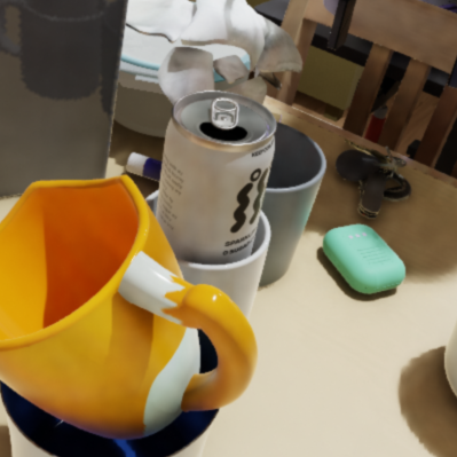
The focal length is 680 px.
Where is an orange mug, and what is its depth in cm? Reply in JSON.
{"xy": [46, 291], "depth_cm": 30.7}
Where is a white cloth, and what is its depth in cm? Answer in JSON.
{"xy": [217, 2], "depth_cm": 53.7}
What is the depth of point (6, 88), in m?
0.457
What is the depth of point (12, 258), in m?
0.295
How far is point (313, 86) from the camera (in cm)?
226.5
